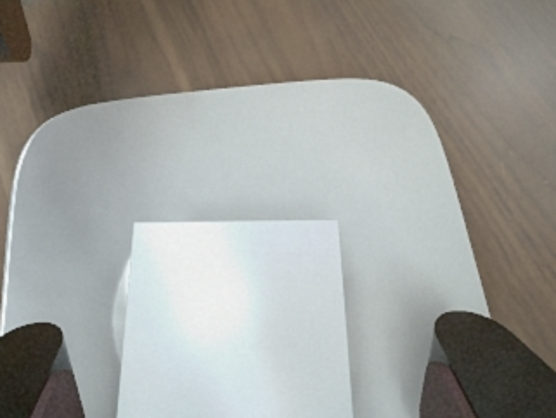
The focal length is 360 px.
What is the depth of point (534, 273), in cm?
18.0
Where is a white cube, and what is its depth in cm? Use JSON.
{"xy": [203, 384], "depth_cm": 10.3}
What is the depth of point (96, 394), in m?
0.16
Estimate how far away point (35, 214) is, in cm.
17.1
